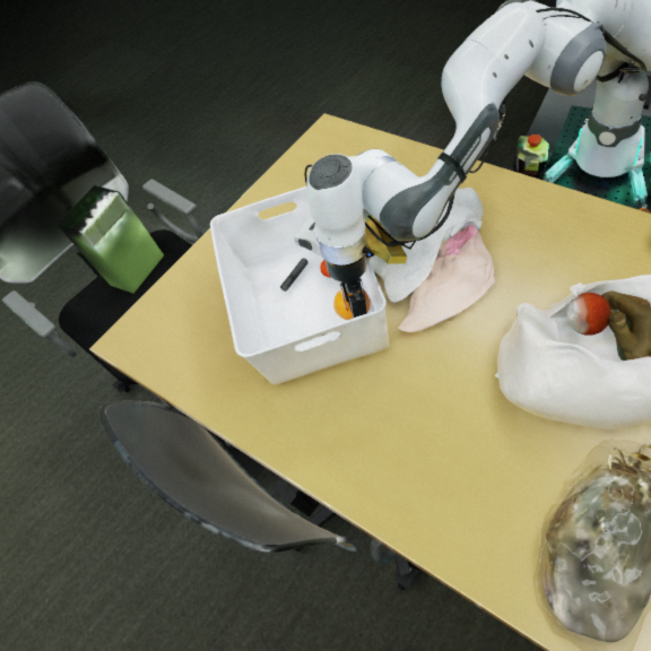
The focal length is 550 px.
how long is the thing, the green box near [109, 220]
In inches, please.
Answer:
12.1 inches
In this picture, how far from the camera is the green box near [109, 220] (inches)?
Answer:
63.1 inches
How wide must the gripper open to fit around the green box near [109, 220] (inches)?
Answer:
7.8 inches
Quick one: depth of the white bag near [597, 379] (inches)?
Answer:
35.7 inches
